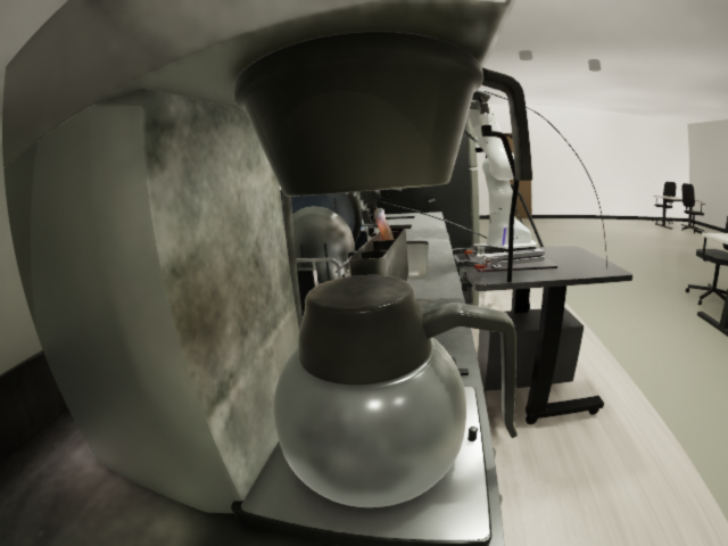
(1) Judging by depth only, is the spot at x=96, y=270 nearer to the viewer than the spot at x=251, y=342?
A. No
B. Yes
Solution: B
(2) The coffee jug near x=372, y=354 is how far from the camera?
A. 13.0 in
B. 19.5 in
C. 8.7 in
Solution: C
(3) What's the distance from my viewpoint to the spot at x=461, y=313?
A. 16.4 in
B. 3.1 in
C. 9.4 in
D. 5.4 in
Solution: C
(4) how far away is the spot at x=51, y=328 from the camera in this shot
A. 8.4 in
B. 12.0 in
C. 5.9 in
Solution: A
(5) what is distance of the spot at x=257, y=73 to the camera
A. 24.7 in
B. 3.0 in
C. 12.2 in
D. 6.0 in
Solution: D
